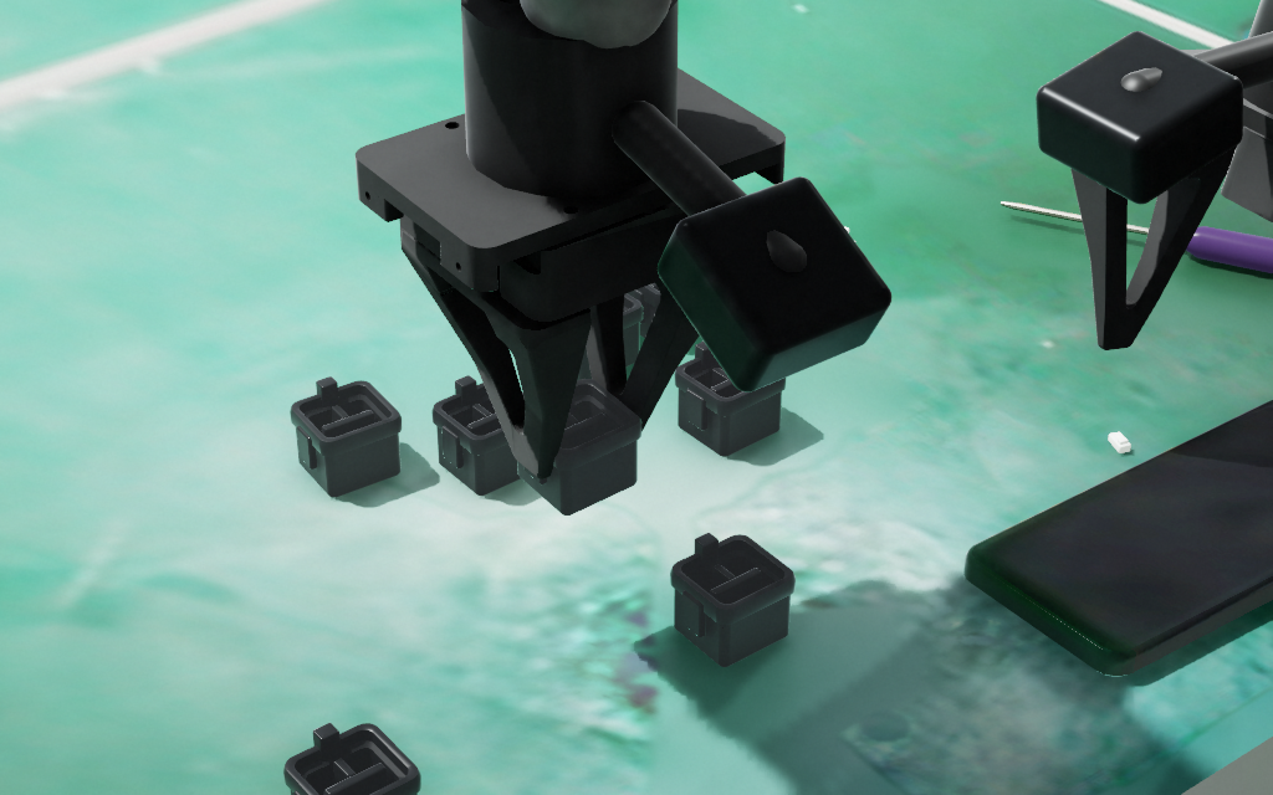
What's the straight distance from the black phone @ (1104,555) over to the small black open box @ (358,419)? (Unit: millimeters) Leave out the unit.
248
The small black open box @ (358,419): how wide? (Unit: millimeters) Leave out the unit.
37
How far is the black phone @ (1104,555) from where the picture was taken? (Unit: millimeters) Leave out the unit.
759
